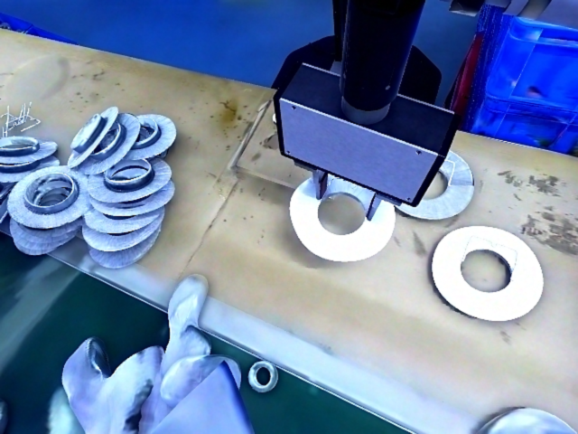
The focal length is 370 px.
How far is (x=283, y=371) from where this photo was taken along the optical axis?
47.5 centimetres

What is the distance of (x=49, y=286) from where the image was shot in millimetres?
586

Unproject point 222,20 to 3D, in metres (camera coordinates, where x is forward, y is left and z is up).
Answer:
(2.008, 0.358, 1.059)

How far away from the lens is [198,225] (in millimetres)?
589

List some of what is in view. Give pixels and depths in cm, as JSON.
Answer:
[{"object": "white ring", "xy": [314, 234], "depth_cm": 43.5}]

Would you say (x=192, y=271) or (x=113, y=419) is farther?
(x=192, y=271)

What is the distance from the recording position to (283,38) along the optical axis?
1862mm

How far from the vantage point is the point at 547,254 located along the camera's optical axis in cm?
48.4

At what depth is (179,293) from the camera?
514 mm

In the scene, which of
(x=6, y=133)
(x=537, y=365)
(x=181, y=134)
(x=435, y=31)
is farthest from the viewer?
(x=435, y=31)

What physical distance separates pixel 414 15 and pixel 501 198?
410mm

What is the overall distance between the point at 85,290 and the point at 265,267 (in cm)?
28.4

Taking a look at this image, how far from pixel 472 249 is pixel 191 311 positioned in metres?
0.38

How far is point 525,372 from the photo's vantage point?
0.43m

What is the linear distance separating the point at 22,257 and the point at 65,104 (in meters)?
0.34

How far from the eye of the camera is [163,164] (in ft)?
2.02

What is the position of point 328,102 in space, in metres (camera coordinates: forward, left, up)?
(0.296, -0.031, 0.091)

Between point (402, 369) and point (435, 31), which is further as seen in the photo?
point (435, 31)
